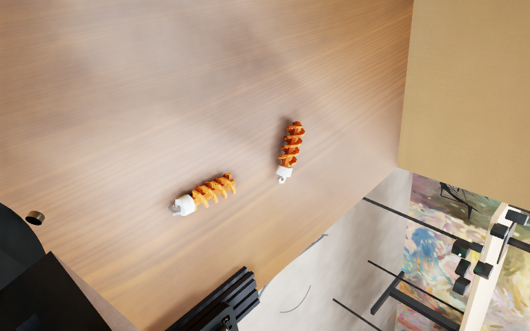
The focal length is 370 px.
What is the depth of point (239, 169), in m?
0.414
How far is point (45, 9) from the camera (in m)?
0.238
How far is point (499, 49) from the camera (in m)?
0.515
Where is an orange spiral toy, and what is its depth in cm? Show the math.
Location: (295, 129)
Opposite edges: (280, 183), (298, 121)
Apparent size = √((298 − 280)² + (183 − 121)²) = 65 px
Physical size ≈ 7.9 cm
Depth = focal length × physical size / apparent size = 370 × 7.9 / 65 = 45.0 cm
